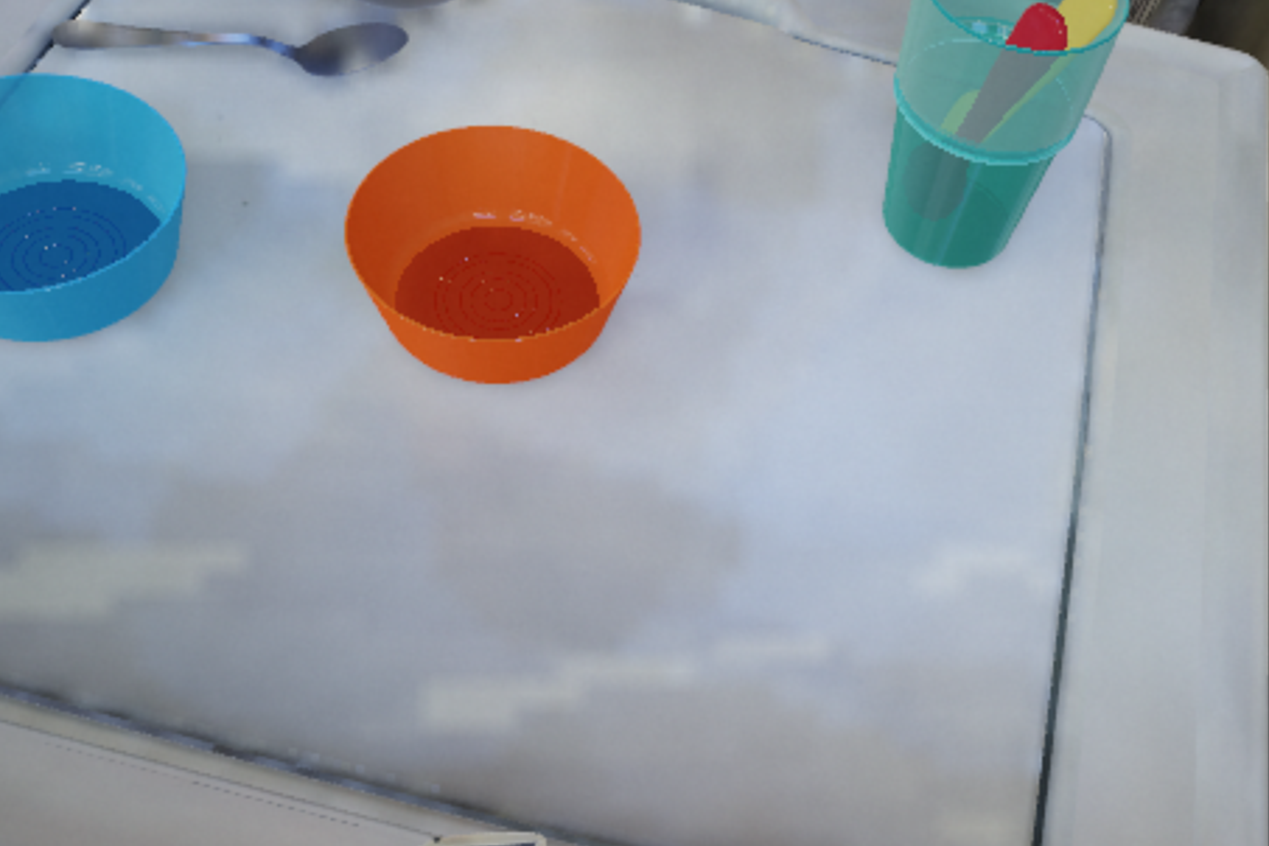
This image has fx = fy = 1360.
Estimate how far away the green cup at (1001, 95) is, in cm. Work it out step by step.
True span ≈ 8.0 cm
Opposite edges: (896, 71), (1083, 114)
Span in pixels = √((1083 − 896)² + (114 − 71)²) = 192 px
Depth = focal length × true span ÷ span in pixels = 1360 × 8.0 ÷ 192 = 56.7 cm
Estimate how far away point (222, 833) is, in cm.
35.5
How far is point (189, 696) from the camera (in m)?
0.476
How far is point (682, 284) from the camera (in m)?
0.618
